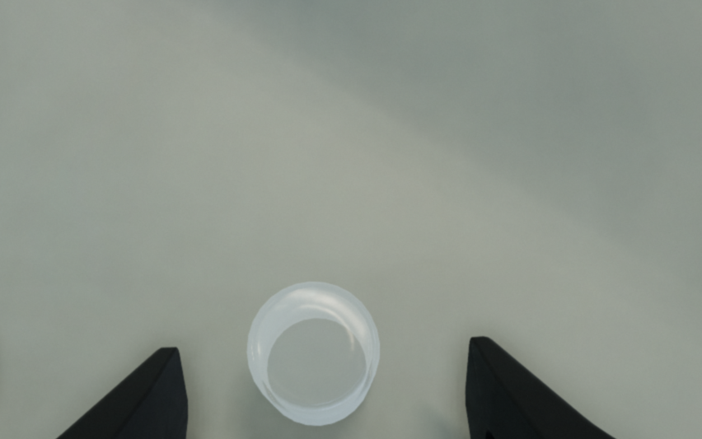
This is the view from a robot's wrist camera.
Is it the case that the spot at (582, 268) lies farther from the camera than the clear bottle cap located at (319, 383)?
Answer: Yes
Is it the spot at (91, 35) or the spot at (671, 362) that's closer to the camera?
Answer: spot at (671, 362)
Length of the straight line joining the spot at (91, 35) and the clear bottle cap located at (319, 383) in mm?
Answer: 102
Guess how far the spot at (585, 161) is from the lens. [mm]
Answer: 155
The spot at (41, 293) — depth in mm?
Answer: 143
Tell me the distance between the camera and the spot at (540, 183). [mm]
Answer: 153
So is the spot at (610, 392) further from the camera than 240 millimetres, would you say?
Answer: No
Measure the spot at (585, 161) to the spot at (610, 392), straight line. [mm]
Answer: 49
